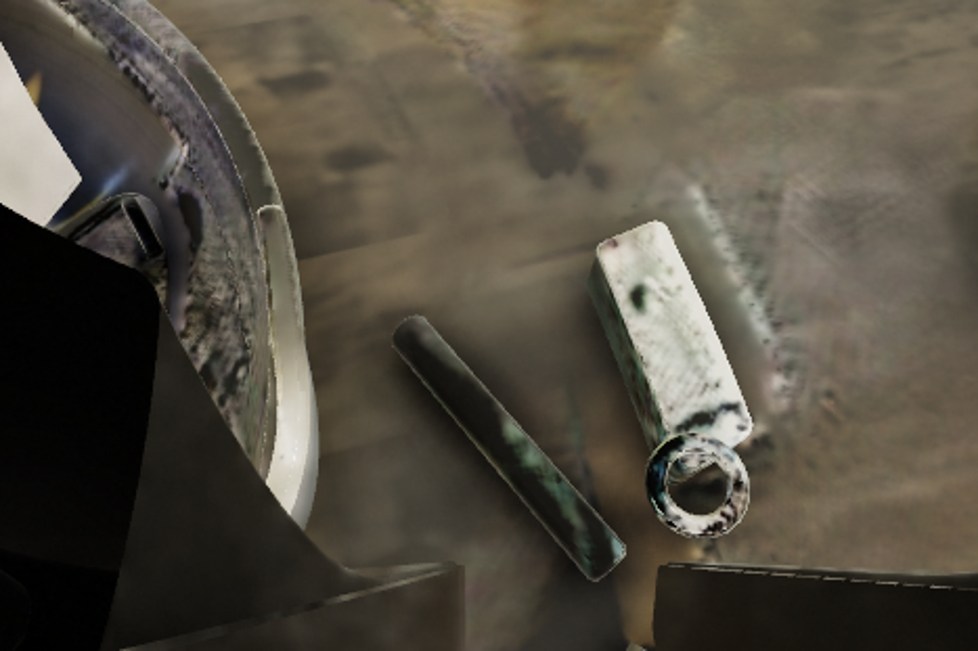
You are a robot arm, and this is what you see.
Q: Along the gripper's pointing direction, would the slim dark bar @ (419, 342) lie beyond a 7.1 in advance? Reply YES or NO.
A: NO.
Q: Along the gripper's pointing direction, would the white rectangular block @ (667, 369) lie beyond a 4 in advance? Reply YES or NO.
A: NO.
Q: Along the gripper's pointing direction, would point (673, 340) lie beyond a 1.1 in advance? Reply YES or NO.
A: YES.
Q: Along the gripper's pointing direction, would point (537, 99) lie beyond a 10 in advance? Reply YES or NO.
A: NO.
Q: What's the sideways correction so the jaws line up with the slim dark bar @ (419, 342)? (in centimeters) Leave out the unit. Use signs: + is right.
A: -2.6
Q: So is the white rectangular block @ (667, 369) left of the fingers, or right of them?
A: right
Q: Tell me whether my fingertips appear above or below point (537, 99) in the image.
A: Below.
